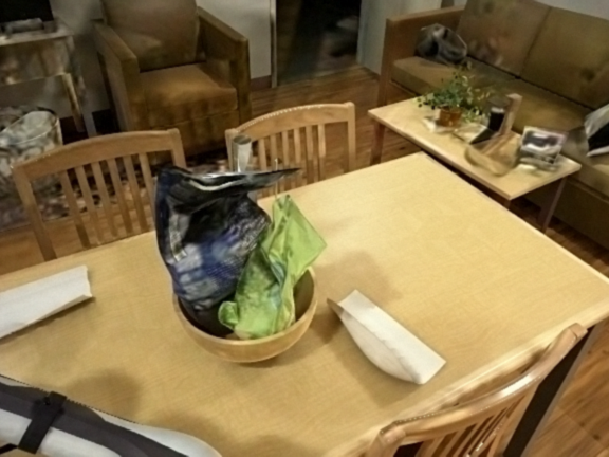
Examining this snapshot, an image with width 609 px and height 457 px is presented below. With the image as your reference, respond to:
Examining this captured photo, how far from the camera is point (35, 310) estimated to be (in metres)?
1.072

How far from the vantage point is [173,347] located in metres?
1.007

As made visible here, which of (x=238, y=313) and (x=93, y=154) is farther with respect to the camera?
(x=93, y=154)

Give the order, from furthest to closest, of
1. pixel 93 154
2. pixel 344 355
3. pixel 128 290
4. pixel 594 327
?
pixel 93 154 → pixel 594 327 → pixel 128 290 → pixel 344 355

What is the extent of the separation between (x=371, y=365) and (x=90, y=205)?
1.003 metres

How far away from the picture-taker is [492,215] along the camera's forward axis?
54.62 inches

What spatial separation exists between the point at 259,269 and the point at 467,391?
18.06 inches

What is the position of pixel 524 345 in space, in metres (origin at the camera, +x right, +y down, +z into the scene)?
(0.453, 0.240, 1.035)

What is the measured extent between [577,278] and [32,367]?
3.948ft

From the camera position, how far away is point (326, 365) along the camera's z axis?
983mm

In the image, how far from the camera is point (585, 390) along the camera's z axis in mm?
1861

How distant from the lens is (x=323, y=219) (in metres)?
1.352

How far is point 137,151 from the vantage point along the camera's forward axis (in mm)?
1512

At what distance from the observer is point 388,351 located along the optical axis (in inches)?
36.83

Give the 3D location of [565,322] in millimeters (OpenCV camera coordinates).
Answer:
(563, 202, 1088)

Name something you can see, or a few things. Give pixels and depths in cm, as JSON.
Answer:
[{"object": "chair", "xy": [340, 112], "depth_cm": 169.8}, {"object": "white serviette", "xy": [60, 293], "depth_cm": 110.7}, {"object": "green bag", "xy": [262, 312], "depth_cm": 92.5}, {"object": "dark blue chips bag", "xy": [198, 245], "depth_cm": 91.6}, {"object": "white paper bag", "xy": [366, 321], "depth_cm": 107.3}]

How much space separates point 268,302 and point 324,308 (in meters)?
0.206

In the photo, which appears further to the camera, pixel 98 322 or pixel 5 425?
pixel 98 322
